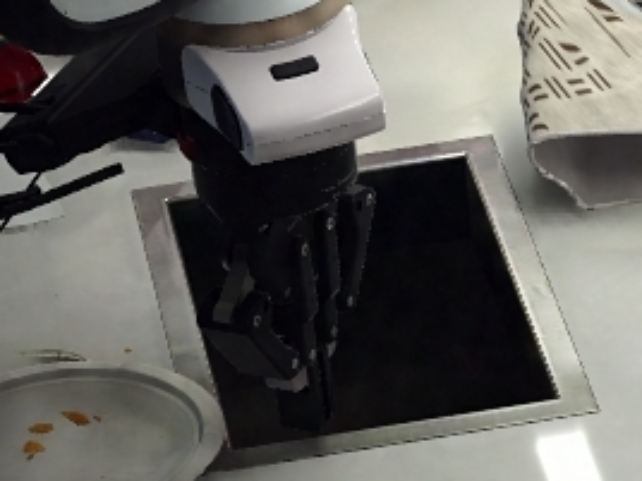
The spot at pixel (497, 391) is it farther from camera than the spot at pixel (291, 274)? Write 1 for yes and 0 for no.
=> 1
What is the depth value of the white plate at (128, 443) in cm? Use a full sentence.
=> The white plate at (128, 443) lies at roughly 241cm from the camera.
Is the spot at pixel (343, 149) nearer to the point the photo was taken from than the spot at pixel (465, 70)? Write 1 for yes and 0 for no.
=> 1
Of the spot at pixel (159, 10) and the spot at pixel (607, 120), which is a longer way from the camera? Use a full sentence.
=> When the spot at pixel (159, 10) and the spot at pixel (607, 120) are compared by camera distance, the farther is the spot at pixel (607, 120).
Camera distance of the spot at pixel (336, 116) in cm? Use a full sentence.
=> The image puts the spot at pixel (336, 116) at a depth of 223cm.
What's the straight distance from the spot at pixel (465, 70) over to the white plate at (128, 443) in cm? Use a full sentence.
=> The 3D distance between the spot at pixel (465, 70) and the white plate at (128, 443) comes to 39cm.
